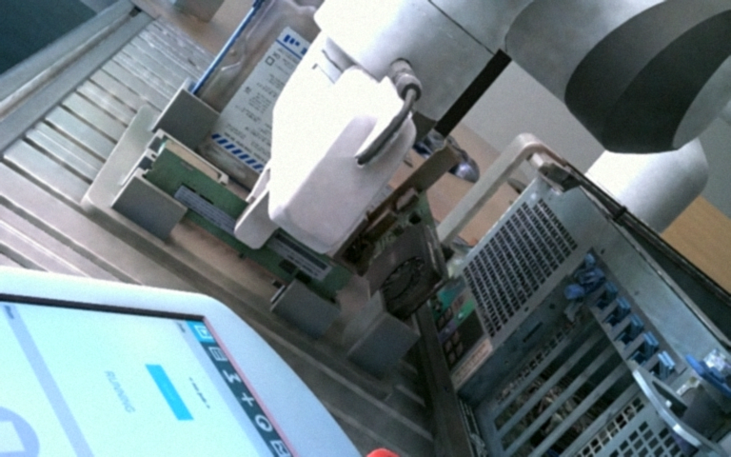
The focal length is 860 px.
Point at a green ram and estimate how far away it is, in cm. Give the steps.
Position in the image: (323, 275)
Endpoints: (153, 169), (337, 293)
Span in the image = √((337 − 153)² + (293 − 169)²) = 222 px
True span ≈ 13.0 cm
Depth = focal length × true span ÷ span in the image = 860 × 13.0 ÷ 222 = 50.4 cm
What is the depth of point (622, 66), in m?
0.442
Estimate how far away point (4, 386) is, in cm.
26.3
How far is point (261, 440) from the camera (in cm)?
33.5
